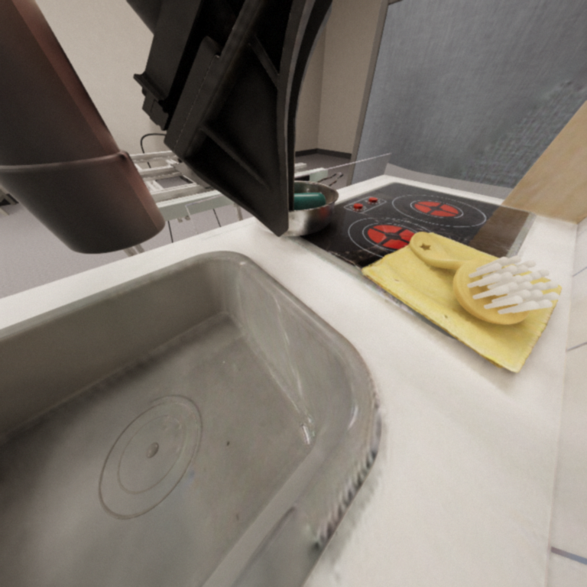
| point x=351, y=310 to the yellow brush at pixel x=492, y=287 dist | 7.9 cm. |
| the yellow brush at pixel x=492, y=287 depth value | 10.1 cm. |
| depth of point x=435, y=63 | 30.2 cm. |
